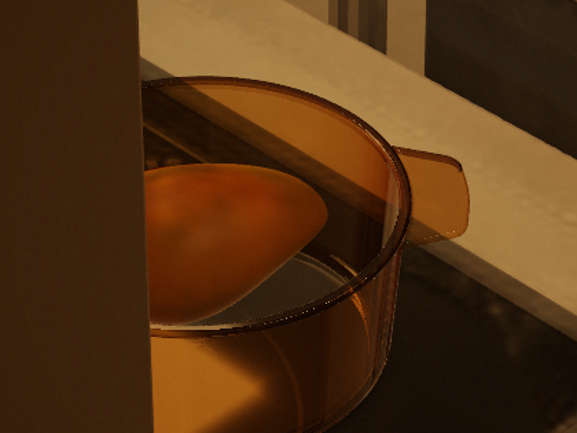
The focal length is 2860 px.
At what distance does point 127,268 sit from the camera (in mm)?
408

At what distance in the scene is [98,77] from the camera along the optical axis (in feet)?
1.26

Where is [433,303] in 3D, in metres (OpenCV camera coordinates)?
(0.030, 0.018, 0.602)

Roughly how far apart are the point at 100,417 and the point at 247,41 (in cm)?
27.9

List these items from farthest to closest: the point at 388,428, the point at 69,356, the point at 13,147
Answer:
the point at 388,428 → the point at 69,356 → the point at 13,147

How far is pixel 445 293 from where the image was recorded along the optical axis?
23.82 inches

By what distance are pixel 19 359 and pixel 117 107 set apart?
3.9 centimetres

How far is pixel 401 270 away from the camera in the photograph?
61.1 centimetres

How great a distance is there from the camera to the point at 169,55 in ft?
2.25

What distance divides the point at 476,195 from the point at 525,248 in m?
0.02

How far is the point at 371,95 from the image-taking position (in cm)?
67.1

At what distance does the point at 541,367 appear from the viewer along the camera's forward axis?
1.921ft

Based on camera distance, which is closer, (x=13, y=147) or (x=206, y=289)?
(x=13, y=147)

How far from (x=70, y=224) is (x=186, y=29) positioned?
0.30 metres

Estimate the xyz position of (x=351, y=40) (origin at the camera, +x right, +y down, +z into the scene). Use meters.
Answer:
(0.015, -0.042, 0.689)

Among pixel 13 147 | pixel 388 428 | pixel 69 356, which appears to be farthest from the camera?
pixel 388 428

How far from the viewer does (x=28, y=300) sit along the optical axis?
0.40m

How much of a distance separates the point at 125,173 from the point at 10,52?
0.03 metres

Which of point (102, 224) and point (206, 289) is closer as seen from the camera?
point (102, 224)

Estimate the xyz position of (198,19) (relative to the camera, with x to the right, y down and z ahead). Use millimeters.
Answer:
(-22, -48, 697)

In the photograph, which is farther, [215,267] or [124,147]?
[215,267]

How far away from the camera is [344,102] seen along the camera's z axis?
0.67m

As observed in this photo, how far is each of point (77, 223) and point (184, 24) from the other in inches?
11.94
